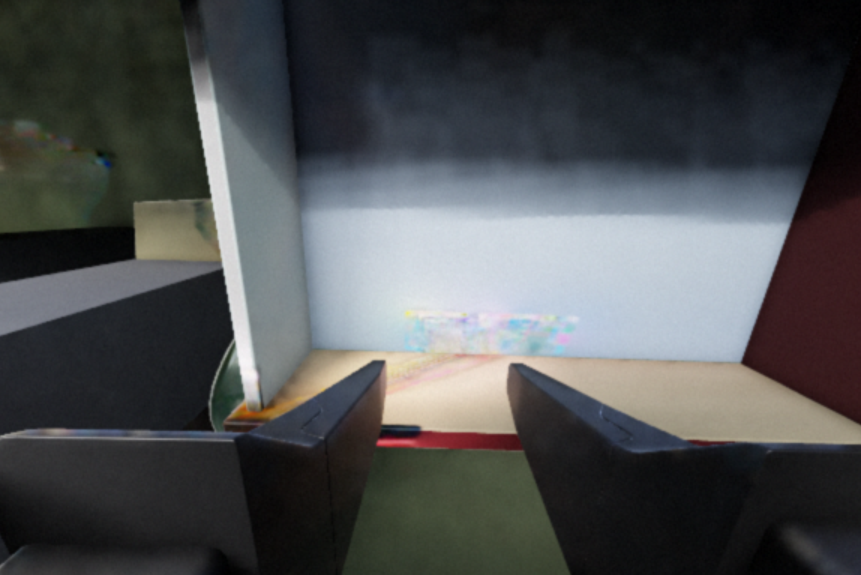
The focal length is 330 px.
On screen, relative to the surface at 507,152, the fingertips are lower.
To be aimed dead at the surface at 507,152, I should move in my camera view up.
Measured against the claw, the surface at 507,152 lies right.
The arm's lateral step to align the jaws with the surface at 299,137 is 0.101 metres left.
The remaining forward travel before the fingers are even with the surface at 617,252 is 0.169 metres.
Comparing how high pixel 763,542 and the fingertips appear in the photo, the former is lower.
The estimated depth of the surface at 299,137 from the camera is 0.243 metres.
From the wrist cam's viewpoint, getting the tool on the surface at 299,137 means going up.
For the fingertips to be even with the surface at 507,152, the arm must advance 0.171 metres.
